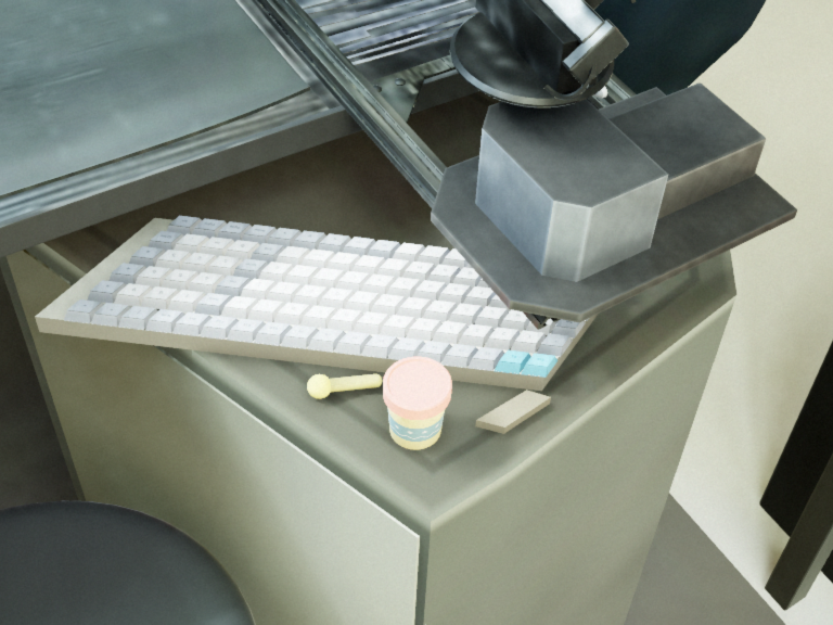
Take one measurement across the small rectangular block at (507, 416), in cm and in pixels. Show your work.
Actual span ≈ 4.9 cm
Opposite edges: (486, 429), (543, 395)
Span in pixels = √((543 - 486)² + (429 - 395)²) = 66 px
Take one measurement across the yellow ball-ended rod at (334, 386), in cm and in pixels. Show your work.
Actual span ≈ 5.0 cm
Opposite edges: (306, 386), (378, 386)
Span in pixels = 378 - 306 = 72 px
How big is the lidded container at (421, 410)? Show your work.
Actual span ≈ 6.4 cm
Opposite edges: (417, 357), (417, 448)
Span in pixels = 448 - 357 = 91 px
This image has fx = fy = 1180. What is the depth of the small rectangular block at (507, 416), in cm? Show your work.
Depth = focal length × actual span / span in pixels = 1180 × 4.9 / 66 = 87.6 cm
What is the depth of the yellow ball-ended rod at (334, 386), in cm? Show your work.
Depth = focal length × actual span / span in pixels = 1180 × 5.0 / 72 = 81.9 cm
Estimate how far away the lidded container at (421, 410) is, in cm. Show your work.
Depth = focal length × actual span / span in pixels = 1180 × 6.4 / 91 = 83.0 cm
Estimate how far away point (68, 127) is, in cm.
82.3
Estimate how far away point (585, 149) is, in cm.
72.8
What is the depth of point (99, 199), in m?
0.79
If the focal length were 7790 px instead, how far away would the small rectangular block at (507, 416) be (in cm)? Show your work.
Depth = focal length × actual span / span in pixels = 7790 × 4.9 / 66 = 578.3 cm
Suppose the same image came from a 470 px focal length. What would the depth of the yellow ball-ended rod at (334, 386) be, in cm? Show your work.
Depth = focal length × actual span / span in pixels = 470 × 5.0 / 72 = 32.6 cm
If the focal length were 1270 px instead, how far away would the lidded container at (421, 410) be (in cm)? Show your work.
Depth = focal length × actual span / span in pixels = 1270 × 6.4 / 91 = 89.3 cm
